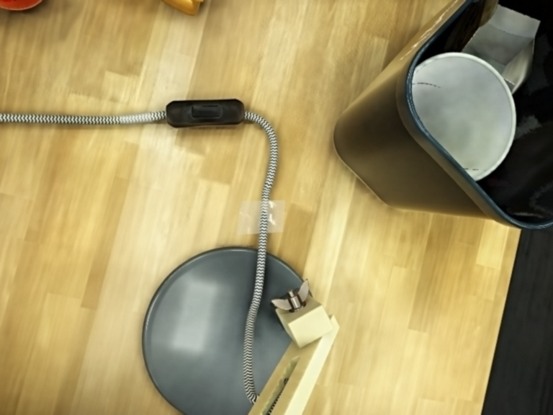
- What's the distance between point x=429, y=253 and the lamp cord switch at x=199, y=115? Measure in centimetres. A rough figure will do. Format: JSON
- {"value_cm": 24}
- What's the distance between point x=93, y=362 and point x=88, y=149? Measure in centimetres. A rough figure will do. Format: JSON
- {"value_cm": 17}
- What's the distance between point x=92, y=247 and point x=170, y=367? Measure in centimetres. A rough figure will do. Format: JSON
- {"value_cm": 12}
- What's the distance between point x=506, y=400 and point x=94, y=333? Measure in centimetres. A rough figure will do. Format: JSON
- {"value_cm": 125}
